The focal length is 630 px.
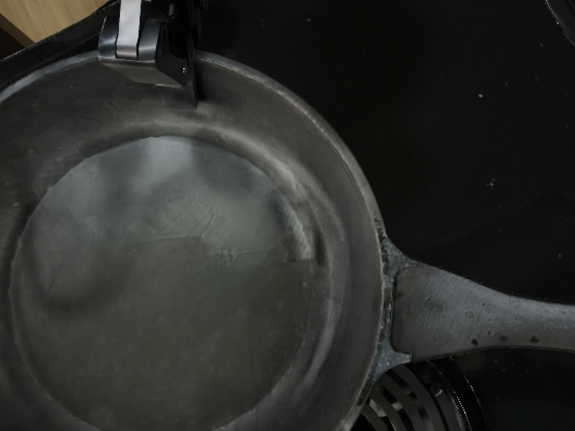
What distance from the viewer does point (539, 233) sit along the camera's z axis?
0.456 meters

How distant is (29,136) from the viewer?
0.386m

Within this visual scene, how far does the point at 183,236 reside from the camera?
1.316 ft

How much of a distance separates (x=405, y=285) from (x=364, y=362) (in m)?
0.048

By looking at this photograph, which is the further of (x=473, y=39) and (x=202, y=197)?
(x=473, y=39)

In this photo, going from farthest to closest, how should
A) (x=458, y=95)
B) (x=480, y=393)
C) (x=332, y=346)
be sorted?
1. (x=458, y=95)
2. (x=480, y=393)
3. (x=332, y=346)

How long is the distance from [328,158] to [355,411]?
0.141 meters

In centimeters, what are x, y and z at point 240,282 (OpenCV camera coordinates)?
(-2.9, 4.2, 39.7)

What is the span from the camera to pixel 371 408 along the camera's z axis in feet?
1.426

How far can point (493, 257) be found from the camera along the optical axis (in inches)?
17.97

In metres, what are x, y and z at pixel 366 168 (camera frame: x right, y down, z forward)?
(0.059, -0.035, 0.472)

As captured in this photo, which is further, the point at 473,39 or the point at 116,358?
the point at 473,39

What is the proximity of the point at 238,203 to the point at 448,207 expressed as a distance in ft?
0.528

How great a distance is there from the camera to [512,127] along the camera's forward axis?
1.535 ft

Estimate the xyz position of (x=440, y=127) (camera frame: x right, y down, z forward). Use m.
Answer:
(0.114, -0.066, 0.472)

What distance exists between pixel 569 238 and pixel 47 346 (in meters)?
0.362

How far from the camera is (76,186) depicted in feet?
1.330

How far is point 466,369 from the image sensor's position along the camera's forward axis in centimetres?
44.8

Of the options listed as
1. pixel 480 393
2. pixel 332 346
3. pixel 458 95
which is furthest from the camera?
pixel 458 95

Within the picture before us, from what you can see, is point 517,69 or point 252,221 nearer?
point 252,221

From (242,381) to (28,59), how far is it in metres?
0.297

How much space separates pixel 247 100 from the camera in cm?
37.9

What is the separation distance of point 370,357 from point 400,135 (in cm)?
19.3
